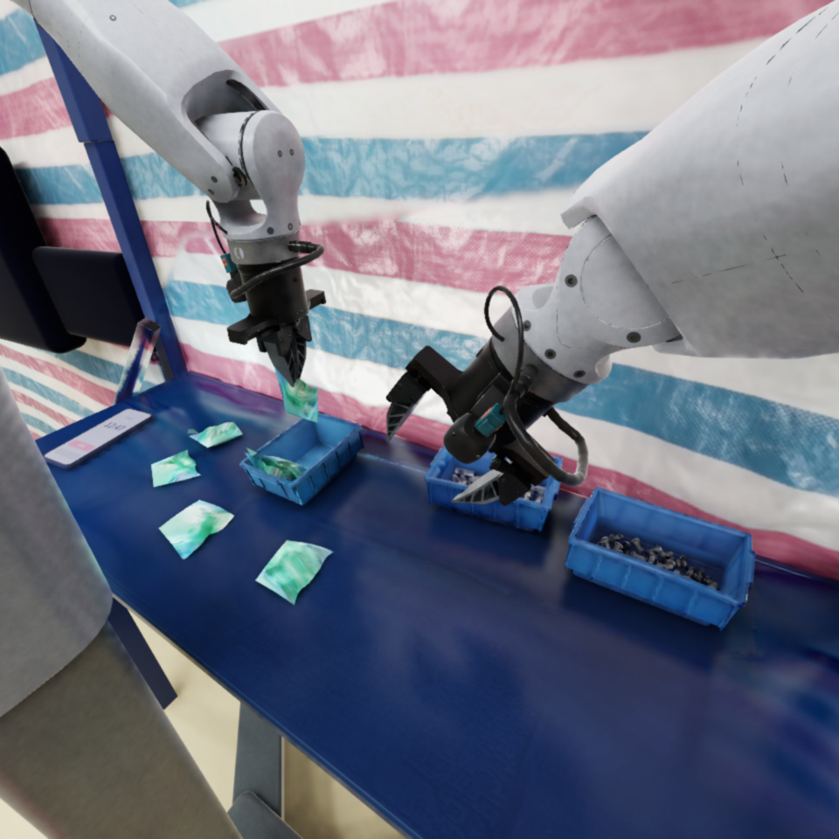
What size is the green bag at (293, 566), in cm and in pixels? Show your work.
True size ~ 6.7 cm
Opposite edges: (275, 591), (311, 543)
Apparent size = sqrt((311 - 275)**2 + (591 - 543)**2) = 60 px
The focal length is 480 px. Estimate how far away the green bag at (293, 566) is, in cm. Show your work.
Depth = focal length * true size / apparent size = 480 * 6.7 / 60 = 53.6 cm
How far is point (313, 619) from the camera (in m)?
0.470
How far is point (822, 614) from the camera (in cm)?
43.6
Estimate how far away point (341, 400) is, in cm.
78.1
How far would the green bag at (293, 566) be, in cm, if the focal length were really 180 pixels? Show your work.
Depth = focal length * true size / apparent size = 180 * 6.7 / 60 = 20.1 cm
